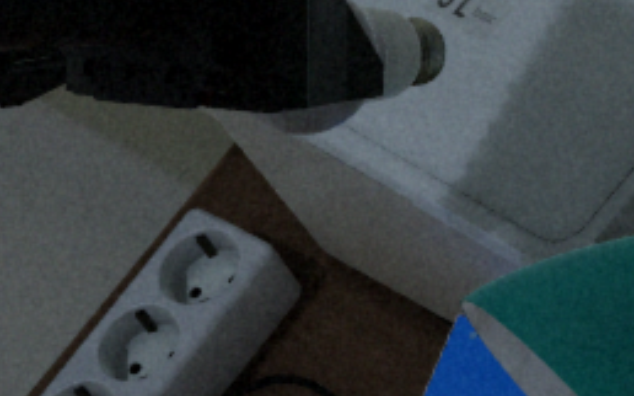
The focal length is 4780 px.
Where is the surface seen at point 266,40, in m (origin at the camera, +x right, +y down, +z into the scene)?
(-0.018, -0.056, 1.687)

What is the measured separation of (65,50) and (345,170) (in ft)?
0.831

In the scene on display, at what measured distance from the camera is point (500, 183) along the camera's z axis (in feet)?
6.184

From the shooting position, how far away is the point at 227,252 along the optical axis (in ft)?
6.937

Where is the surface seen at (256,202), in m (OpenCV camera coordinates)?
(-0.027, 0.002, 2.151)

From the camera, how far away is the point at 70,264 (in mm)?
2935

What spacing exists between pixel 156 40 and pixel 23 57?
0.386 metres

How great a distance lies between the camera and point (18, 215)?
9.761 feet

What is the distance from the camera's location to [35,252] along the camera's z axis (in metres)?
2.952

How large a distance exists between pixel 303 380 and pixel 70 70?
1.233 feet

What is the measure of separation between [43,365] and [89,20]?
1.258m

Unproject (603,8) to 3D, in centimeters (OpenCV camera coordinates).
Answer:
(11.5, -7.6, 191.4)

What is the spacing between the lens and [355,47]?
68.62 inches

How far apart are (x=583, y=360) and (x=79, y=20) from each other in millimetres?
210

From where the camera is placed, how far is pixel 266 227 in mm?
2141

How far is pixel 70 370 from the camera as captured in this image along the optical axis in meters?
2.090

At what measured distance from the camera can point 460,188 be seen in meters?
1.891
